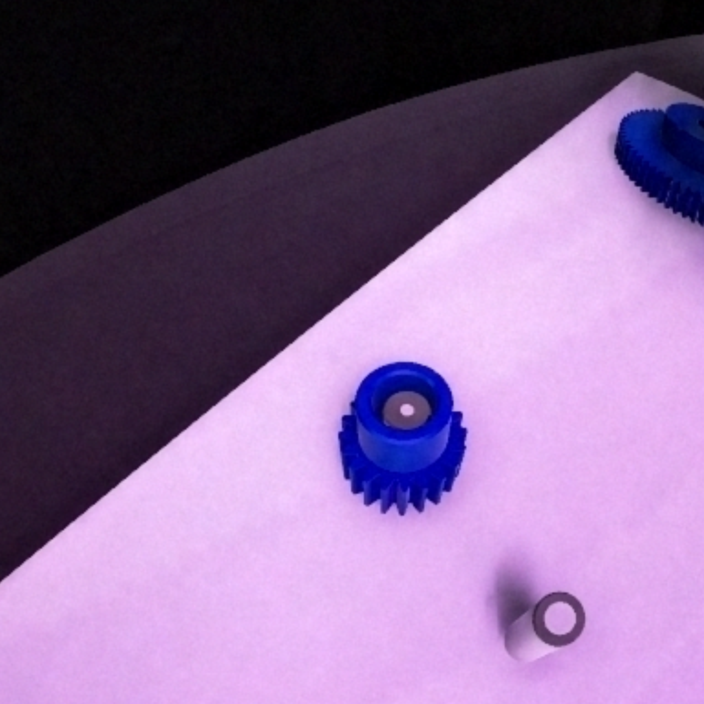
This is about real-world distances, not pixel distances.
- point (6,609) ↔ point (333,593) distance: 65 mm
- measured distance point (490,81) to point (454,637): 221 mm
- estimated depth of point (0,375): 129 mm
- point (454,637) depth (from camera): 79 mm
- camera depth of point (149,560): 89 mm
